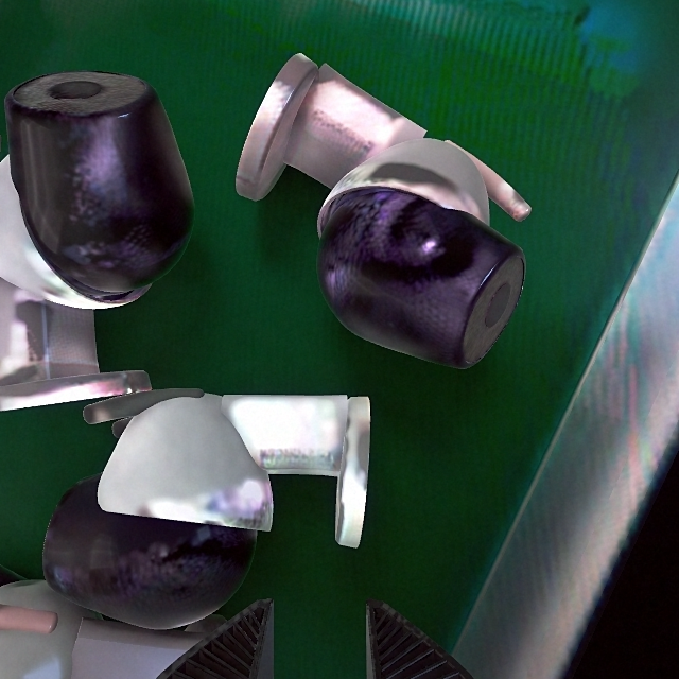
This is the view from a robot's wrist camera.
What's the distance from my viewpoint to the spot at column 27, row 292 in m?
Answer: 0.263 metres
In this picture, how far from the camera is the spot at column 73, row 74 in m?
Answer: 0.239 metres
For this image, determine the depth of the spot at column 411, row 176. (Unit: m)
Answer: 0.241 metres
